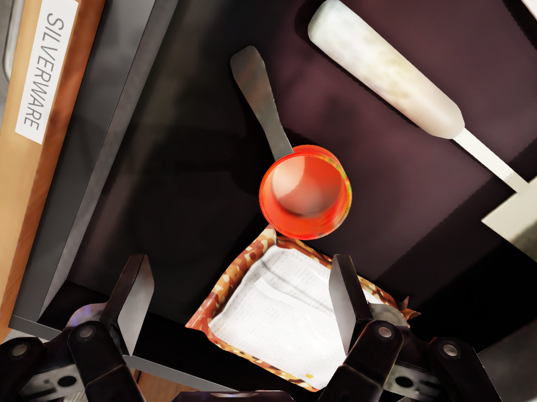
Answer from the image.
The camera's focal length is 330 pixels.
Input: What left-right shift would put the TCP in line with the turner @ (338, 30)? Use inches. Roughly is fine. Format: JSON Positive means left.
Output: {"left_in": -2}
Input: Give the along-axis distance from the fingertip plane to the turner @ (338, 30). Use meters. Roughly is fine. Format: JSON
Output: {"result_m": 0.08}
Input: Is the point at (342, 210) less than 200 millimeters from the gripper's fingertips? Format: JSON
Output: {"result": true}
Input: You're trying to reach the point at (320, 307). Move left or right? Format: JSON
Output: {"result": "right"}
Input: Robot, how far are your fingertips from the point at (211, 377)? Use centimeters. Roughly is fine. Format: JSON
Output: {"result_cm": 21}
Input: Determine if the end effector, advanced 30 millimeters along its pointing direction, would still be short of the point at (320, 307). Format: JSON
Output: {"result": true}
